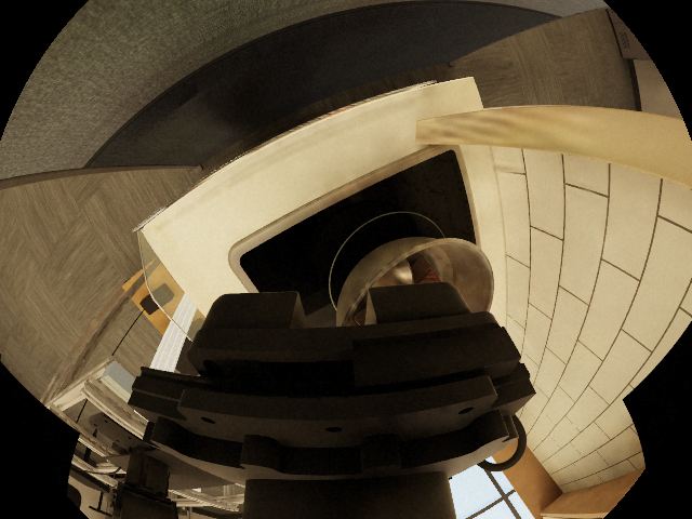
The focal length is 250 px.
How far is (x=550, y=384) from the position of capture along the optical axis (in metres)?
0.222

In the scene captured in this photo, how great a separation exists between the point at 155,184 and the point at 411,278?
88.4 centimetres

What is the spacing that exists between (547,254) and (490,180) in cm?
8.5

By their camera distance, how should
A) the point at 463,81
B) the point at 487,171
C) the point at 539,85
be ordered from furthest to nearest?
1. the point at 539,85
2. the point at 487,171
3. the point at 463,81

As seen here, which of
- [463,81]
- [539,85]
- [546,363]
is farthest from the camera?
[539,85]

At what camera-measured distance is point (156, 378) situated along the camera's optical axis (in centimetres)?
3.8

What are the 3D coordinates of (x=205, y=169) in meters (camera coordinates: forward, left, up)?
(0.694, 0.454, 0.293)

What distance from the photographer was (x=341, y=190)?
161 millimetres

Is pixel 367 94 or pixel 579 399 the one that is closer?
pixel 579 399

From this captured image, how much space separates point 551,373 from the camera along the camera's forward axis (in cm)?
21.6

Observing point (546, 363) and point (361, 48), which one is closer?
point (546, 363)

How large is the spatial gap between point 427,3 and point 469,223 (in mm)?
348

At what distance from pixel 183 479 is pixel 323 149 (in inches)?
18.92

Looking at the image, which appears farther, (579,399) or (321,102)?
(321,102)

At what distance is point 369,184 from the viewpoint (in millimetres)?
164

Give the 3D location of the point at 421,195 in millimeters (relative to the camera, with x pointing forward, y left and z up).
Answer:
(177, -56, 48)

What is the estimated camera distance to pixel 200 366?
4.0 centimetres

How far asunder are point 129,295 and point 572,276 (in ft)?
2.622

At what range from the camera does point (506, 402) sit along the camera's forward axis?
3.2cm

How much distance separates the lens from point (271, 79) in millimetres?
348

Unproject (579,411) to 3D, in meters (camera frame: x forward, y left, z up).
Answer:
(0.169, -0.281, -0.183)

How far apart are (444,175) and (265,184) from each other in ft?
0.429

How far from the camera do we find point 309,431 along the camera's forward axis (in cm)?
3.1
